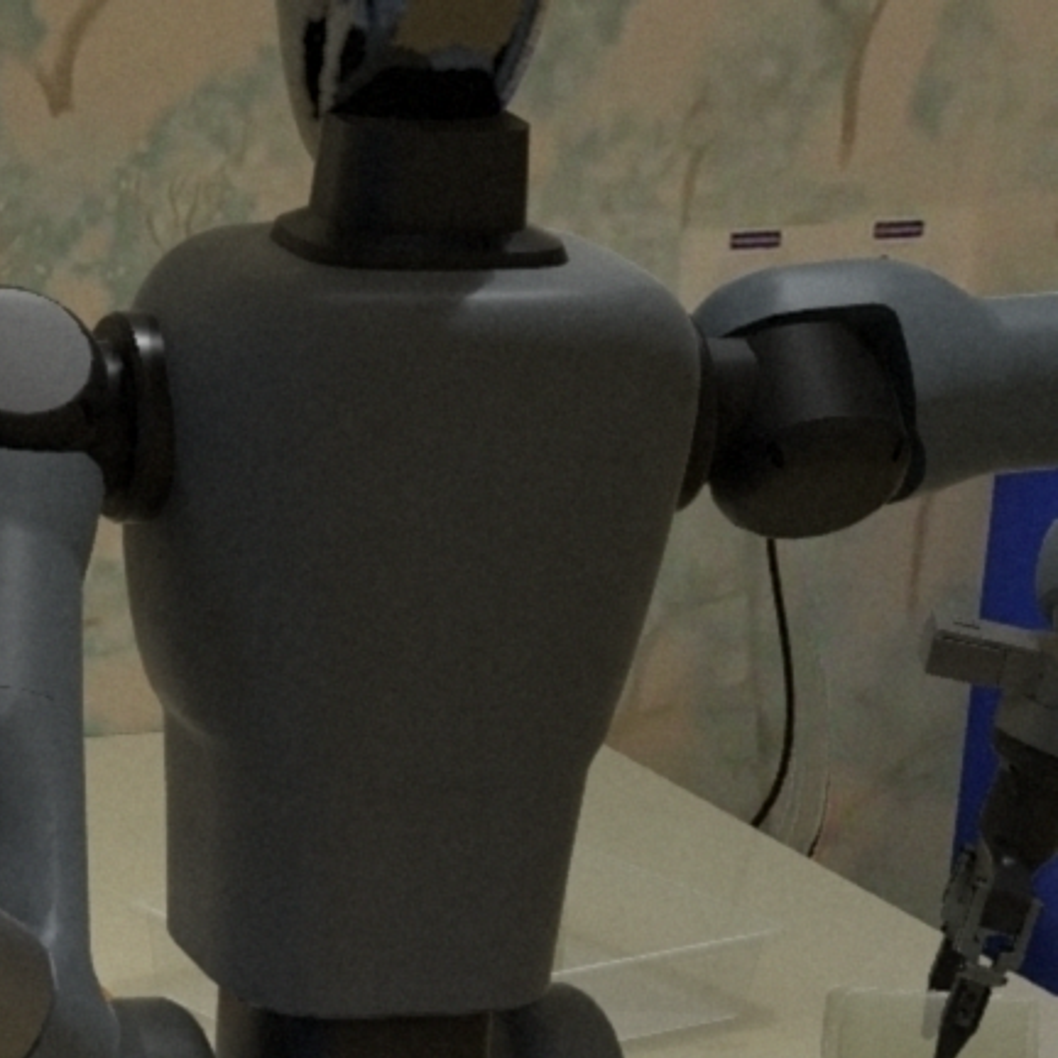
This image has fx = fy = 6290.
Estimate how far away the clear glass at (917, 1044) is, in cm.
362.3
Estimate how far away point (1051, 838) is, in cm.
356.4
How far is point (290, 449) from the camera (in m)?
2.99
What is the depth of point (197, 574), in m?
3.04
